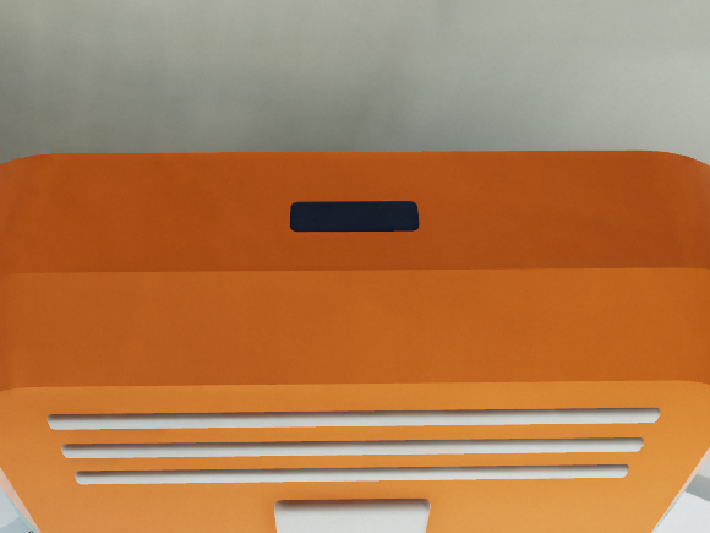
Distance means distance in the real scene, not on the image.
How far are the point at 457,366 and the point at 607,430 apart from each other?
13mm

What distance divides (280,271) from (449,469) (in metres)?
0.02

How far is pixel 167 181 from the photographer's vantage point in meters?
0.06

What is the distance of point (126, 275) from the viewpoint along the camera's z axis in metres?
0.05

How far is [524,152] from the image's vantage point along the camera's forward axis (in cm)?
6.1

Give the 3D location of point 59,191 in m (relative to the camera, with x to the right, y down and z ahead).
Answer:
(-0.019, -0.005, 0.058)

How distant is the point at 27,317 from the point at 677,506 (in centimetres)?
28.0

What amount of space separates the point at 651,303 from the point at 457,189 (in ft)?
0.05

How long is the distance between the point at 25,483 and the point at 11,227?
0.02 metres

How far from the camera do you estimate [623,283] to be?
5.5 cm

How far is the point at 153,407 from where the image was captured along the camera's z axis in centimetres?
5.7

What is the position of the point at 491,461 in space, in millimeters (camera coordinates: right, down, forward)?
(10, 14, 64)

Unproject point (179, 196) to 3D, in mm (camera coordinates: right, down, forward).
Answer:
(-12, -5, 58)

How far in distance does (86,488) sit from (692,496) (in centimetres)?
26.2

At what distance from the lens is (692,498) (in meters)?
0.29

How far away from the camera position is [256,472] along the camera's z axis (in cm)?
6.4

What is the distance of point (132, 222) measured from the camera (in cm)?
5.7

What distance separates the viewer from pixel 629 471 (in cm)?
6.5
